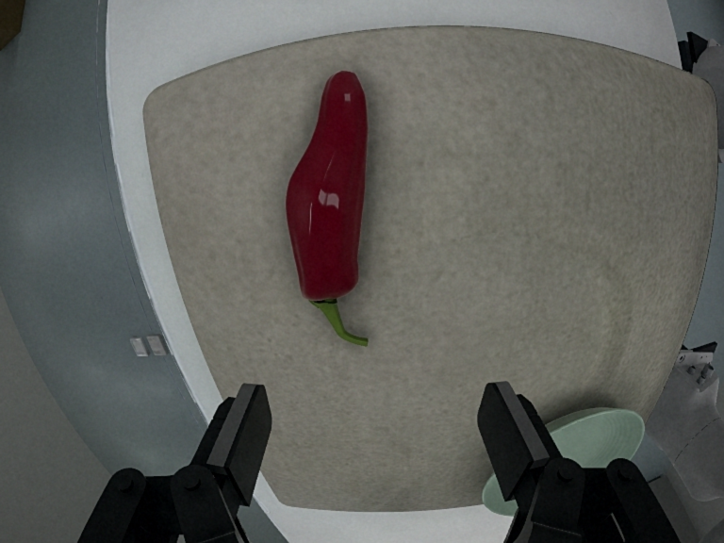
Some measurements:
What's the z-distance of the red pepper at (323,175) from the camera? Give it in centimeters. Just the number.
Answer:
15.4
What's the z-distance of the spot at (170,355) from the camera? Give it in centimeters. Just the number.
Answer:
132.3
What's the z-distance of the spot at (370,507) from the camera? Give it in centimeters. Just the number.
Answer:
33.2
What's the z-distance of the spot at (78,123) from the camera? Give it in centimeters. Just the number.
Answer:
93.0
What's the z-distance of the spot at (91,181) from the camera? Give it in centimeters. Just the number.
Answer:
103.0
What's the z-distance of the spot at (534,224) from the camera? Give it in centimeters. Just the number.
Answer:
18.9
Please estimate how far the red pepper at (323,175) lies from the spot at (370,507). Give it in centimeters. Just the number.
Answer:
39.5
